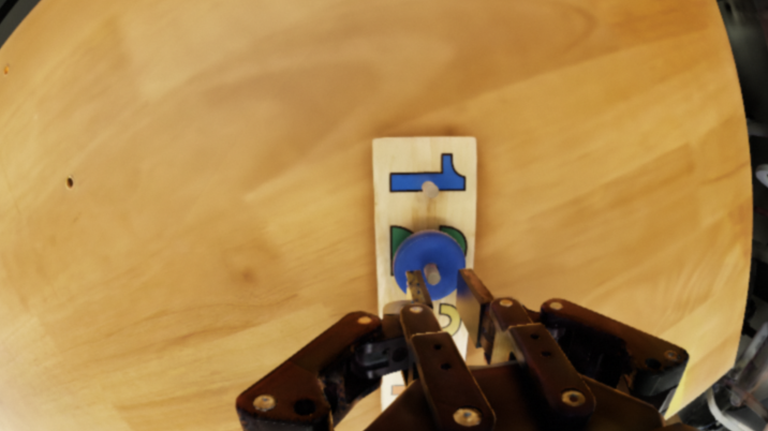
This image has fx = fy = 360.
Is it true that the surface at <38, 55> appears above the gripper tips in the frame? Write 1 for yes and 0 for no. 1.
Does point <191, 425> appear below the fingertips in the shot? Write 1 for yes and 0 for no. 1.
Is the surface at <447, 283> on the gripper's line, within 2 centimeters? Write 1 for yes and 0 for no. 1
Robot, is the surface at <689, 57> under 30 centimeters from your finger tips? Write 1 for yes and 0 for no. 1
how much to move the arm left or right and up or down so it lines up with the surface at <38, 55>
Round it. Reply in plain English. Shift 28 centimeters left and 16 centimeters up.
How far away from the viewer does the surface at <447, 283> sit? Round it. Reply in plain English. The surface at <447, 283> sits about 18 centimeters away.
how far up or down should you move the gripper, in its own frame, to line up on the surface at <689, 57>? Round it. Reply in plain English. Shift 15 centimeters up.
